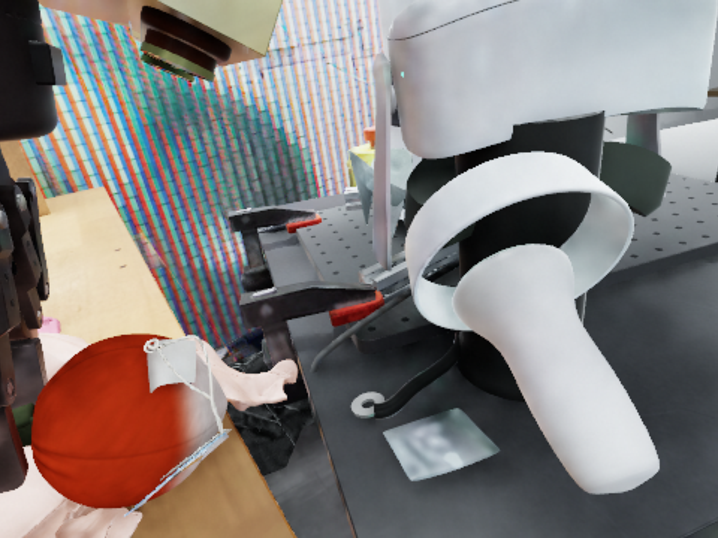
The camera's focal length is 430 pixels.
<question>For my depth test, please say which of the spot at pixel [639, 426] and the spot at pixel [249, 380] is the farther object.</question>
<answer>The spot at pixel [249, 380].</answer>
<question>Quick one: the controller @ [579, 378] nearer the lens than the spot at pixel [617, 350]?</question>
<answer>Yes.</answer>
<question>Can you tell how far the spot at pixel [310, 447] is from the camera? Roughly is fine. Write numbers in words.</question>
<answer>Fifty-four inches.</answer>
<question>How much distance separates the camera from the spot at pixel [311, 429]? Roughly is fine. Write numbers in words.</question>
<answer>Fifty-seven inches.</answer>
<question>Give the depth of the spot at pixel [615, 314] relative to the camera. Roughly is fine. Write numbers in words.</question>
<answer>Twelve inches.</answer>
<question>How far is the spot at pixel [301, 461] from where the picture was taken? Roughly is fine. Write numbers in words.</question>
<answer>Fifty-three inches.</answer>
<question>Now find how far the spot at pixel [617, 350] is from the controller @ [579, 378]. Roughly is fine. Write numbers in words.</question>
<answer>Six inches.</answer>
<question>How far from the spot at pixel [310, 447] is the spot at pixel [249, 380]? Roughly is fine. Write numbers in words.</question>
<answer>Forty-six inches.</answer>
